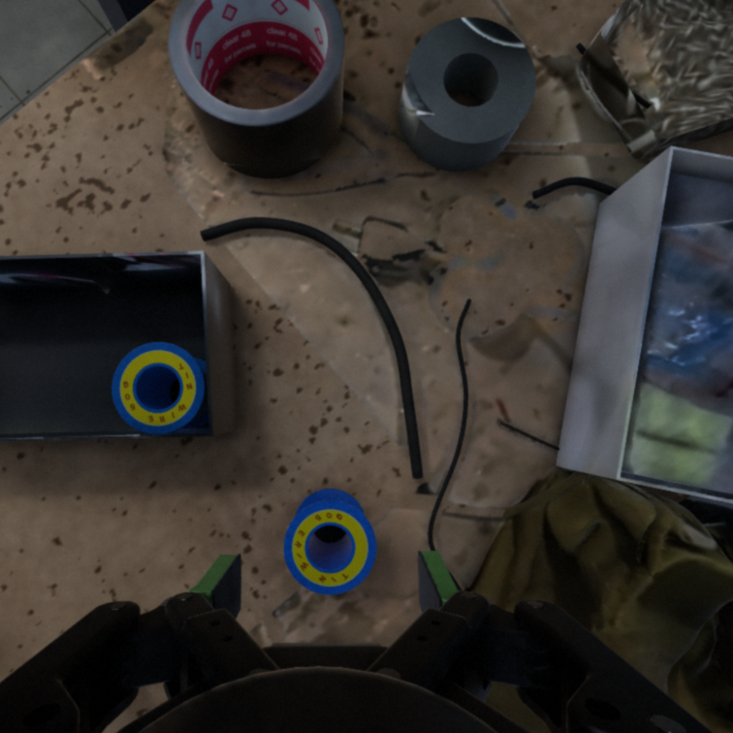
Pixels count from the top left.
The dark grey tape roll at x=462, y=44 appears at a camera distance of 26.7 centimeters.
The blue solder spool at x=335, y=577 appears at a camera distance of 20.0 centimeters.
The black tray at x=35, y=319 appears at a camera distance of 24.3 centimeters.
The spot at x=284, y=496 appears at a camera distance of 24.6 centimeters.
The spot at x=16, y=146 appears at a camera distance of 26.0 centimeters.
